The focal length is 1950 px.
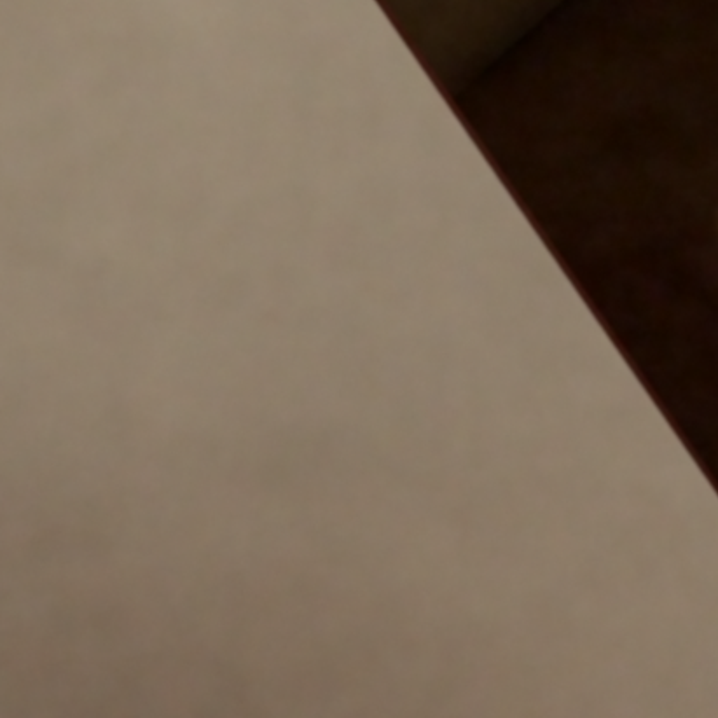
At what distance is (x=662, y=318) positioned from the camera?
1.018 feet

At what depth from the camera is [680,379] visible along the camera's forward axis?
0.32 metres

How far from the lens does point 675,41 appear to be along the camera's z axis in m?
0.36

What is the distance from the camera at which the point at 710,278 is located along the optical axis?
292mm
